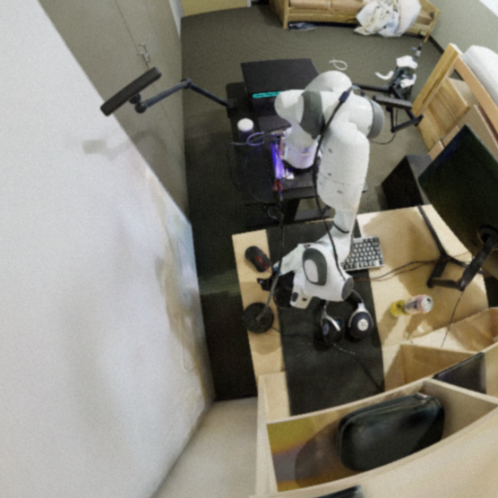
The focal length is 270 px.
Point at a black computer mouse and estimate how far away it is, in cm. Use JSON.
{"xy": [264, 264], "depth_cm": 103.3}
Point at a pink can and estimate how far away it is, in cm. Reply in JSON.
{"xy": [426, 300], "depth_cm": 76.2}
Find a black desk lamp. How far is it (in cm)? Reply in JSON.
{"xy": [259, 322], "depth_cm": 98.8}
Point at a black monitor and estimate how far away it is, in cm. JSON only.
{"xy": [485, 187], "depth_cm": 62.3}
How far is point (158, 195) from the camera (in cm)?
123.2
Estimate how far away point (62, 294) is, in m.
0.45
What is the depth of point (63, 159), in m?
0.49
